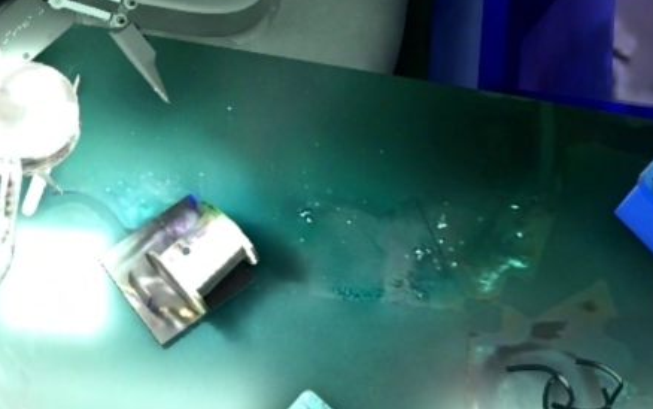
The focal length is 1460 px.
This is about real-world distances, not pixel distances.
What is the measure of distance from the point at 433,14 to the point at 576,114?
800 millimetres

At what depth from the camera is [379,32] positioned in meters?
1.641

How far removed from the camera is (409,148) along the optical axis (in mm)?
1129

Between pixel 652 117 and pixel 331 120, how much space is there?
1.678 ft

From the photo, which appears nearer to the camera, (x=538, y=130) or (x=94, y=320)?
(x=94, y=320)

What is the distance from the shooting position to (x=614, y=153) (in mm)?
1152

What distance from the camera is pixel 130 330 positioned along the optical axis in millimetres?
1068

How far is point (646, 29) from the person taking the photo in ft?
5.029

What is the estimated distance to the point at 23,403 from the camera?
1.046 m

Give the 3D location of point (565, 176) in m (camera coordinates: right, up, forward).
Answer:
(0.188, 0.022, 1.142)

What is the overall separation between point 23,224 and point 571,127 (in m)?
0.429

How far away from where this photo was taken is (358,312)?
1094 millimetres

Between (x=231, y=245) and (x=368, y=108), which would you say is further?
(x=368, y=108)

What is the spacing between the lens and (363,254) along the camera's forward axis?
1.105 meters

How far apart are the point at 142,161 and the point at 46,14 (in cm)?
19.9

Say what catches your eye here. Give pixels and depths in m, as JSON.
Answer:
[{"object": "solder spool", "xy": [188, 278], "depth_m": 1.021}]

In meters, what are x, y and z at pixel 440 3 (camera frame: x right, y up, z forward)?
(0.148, 0.260, 1.887)
